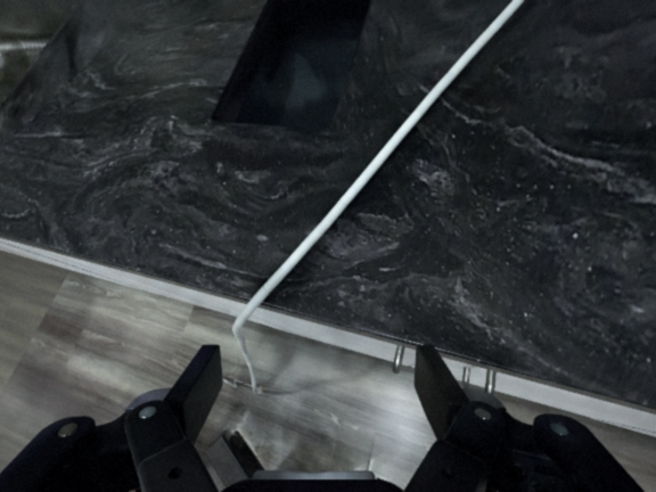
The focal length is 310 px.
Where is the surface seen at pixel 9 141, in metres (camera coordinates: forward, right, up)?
(0.412, -0.424, 0.139)

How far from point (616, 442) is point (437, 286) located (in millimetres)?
1046

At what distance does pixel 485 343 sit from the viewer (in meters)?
0.222

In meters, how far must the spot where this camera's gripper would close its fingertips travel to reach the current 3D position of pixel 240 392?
1.071

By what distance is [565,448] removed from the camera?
0.265 ft

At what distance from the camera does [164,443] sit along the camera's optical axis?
81mm

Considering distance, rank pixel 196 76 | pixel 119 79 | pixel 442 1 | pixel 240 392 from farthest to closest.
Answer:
pixel 240 392
pixel 119 79
pixel 196 76
pixel 442 1

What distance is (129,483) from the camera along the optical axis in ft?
0.292

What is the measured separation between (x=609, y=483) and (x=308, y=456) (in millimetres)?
1084

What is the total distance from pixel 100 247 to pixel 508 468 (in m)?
0.368

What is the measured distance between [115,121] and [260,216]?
255 mm

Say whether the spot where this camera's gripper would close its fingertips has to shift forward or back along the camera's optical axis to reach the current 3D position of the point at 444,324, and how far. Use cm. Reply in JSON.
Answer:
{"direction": "forward", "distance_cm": 7.9}

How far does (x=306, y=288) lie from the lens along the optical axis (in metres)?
0.260

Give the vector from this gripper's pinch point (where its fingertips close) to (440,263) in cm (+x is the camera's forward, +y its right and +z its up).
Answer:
(9.6, 9.3, 3.6)

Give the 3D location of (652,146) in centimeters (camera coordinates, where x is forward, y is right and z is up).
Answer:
(25.2, 25.7, 7.9)

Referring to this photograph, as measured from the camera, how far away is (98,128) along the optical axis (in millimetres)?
388

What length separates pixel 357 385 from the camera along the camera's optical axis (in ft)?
3.339

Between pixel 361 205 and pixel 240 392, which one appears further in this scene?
pixel 240 392

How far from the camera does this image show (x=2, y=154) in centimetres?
40.5

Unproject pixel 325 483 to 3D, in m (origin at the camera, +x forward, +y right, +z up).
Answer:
(0.074, -0.001, -0.056)

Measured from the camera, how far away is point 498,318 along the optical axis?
0.742 feet

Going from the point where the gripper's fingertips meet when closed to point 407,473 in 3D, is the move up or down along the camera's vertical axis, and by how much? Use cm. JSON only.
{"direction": "down", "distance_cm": 60.5}

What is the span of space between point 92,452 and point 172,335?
1.270 metres

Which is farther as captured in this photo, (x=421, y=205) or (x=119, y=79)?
(x=119, y=79)

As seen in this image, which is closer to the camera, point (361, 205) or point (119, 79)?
point (361, 205)

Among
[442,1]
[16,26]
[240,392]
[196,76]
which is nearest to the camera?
[442,1]

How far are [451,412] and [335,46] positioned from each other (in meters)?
0.608
